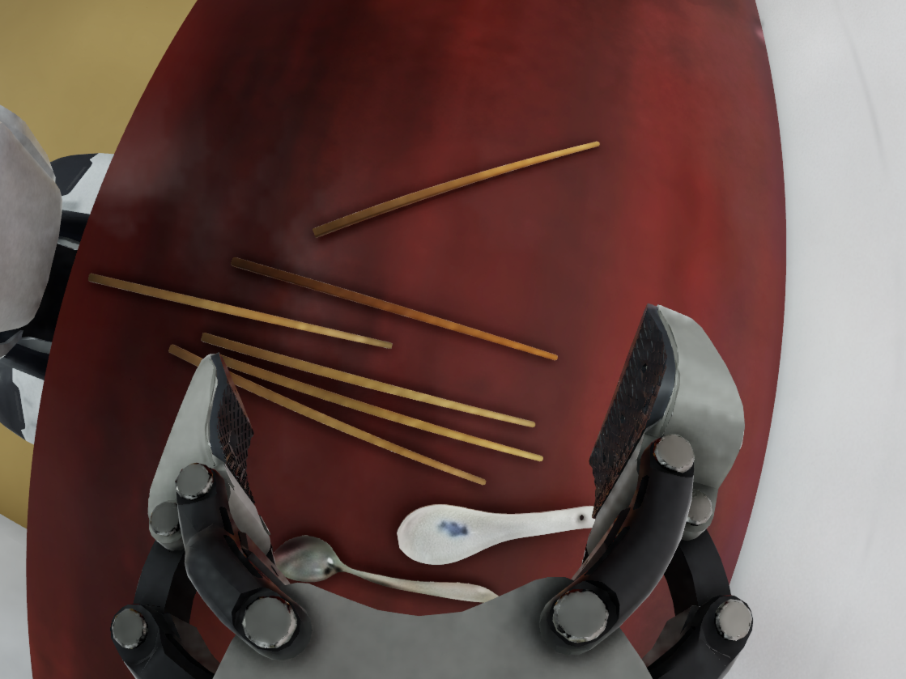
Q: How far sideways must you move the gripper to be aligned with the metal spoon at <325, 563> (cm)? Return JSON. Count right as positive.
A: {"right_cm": -6.7}
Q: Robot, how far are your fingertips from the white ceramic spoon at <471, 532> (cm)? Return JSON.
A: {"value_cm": 23.2}
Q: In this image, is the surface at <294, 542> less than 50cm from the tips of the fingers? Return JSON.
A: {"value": true}
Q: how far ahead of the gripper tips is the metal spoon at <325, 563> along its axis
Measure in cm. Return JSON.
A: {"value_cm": 0.9}
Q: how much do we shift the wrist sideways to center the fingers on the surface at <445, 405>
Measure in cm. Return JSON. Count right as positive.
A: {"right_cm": 1.7}
